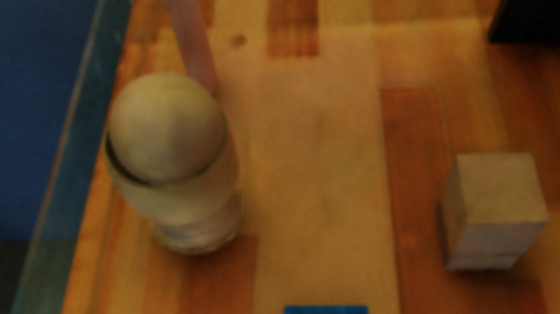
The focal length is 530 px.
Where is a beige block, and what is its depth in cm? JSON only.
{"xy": [511, 207], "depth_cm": 18.8}
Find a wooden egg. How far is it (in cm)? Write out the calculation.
Position in the image: (143, 120)
Opposite edges: (110, 128), (222, 128)
Span in pixels = 222 - 110 = 112 px
Real span ≈ 3.7 cm
Distance from the camera = focal length * real span / span in pixels = 530 * 3.7 / 112 = 17.5 cm
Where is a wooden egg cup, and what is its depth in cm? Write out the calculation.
Position in the image: (203, 197)
Opposite edges: (119, 193), (239, 175)
Span in pixels = sqrt((239 - 119)^2 + (193 - 175)^2) = 121 px
Real span ≈ 4.3 cm
Distance from the camera = focal length * real span / span in pixels = 530 * 4.3 / 121 = 18.8 cm
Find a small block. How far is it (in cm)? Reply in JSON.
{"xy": [474, 263], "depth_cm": 21.6}
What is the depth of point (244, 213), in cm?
23.5
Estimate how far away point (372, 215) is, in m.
0.236
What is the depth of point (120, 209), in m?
0.239
